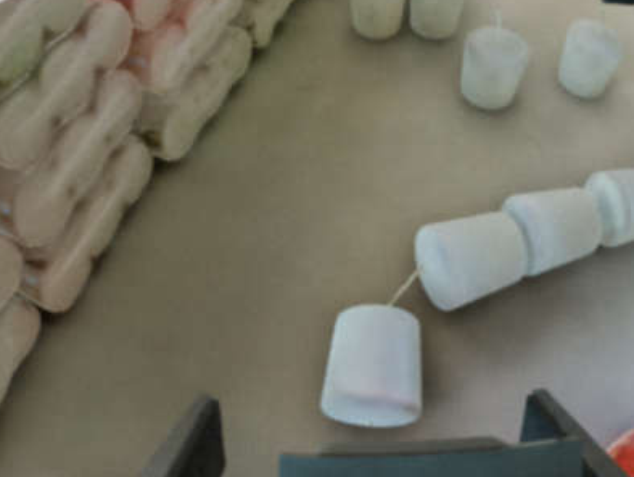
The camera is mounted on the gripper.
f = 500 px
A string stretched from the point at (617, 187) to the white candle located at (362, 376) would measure 145mm.
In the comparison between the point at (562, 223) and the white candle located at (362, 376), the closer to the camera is the white candle located at (362, 376).
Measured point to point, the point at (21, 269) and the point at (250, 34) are 198mm apart.
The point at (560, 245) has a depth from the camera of 196mm.
